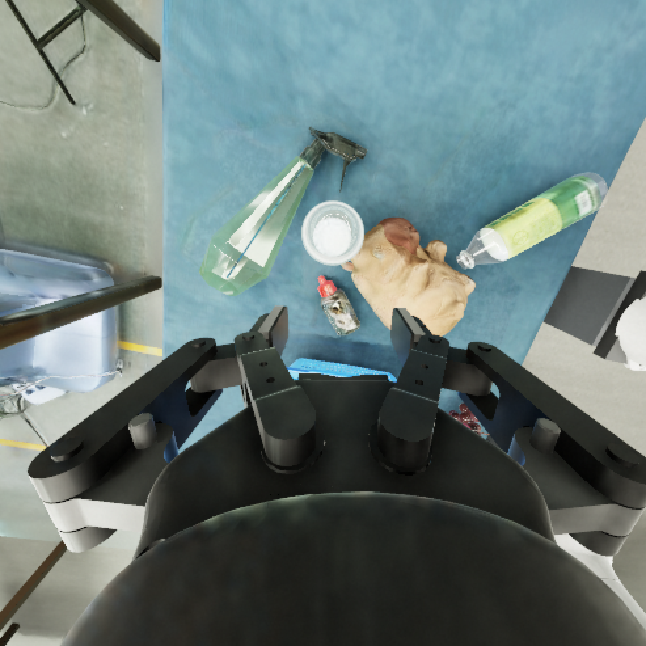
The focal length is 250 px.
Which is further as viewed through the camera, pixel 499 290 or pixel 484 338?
pixel 484 338

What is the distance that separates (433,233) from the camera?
0.39 meters

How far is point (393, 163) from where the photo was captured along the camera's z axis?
0.35 metres

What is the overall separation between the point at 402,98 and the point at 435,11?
107mm

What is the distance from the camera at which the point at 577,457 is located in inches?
2.38

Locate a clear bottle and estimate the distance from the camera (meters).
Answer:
(543,220), 0.322 meters

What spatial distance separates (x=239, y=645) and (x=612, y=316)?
27.36 inches

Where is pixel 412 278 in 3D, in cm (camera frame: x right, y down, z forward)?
(11.4, -6.0, 29.8)

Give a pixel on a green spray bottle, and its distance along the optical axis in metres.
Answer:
[229, 265], 0.355 metres

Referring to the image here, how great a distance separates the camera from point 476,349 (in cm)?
9.9

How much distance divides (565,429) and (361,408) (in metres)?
0.05

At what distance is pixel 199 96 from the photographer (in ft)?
1.10

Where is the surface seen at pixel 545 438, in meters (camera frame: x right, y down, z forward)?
(0.058, 0.029, 0.064)

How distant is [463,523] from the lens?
0.03 metres

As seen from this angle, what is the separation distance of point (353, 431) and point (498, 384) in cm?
5.6

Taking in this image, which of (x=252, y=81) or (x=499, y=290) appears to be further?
(x=499, y=290)

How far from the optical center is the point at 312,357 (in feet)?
1.65

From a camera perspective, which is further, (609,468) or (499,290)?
(499,290)

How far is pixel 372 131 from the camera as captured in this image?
1.112ft
